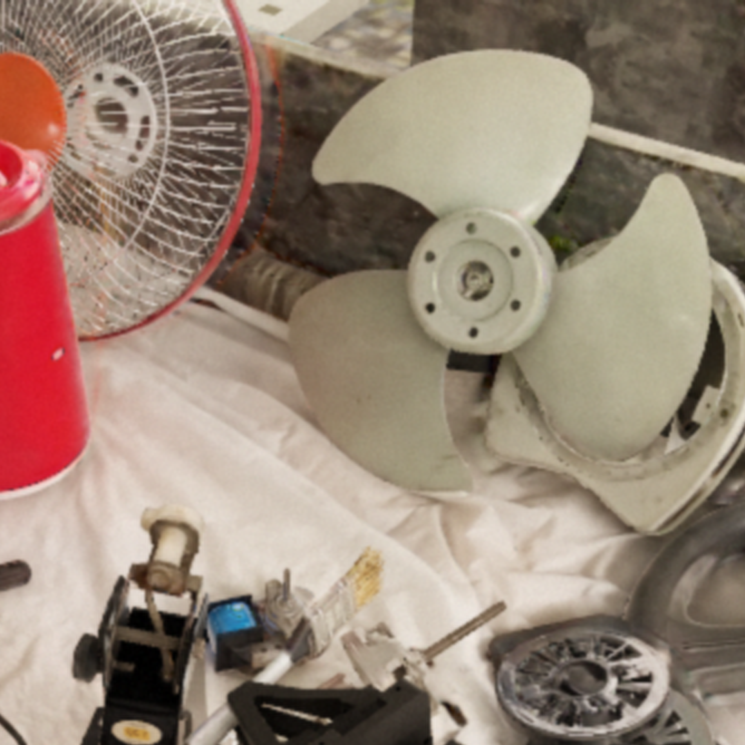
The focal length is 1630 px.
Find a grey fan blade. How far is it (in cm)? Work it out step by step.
Position in the image: (433, 139)
Endpoints: (292, 311), (700, 221)
Size in the image = sqrt((700 - 292)^2 + (311 - 221)^2) = 418 px
True size ≈ 35.3 cm
Distance from the camera = focal length * true size / size in the image = 1630 * 35.3 / 418 = 137.7 cm
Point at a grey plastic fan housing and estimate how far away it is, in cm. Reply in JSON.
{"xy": [632, 498], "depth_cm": 128.9}
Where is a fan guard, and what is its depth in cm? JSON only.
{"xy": [27, 92], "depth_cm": 131.7}
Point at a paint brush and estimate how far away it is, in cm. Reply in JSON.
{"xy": [306, 641], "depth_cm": 80.8}
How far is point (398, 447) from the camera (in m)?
1.33
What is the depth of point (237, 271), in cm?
146.5
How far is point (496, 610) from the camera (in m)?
1.12
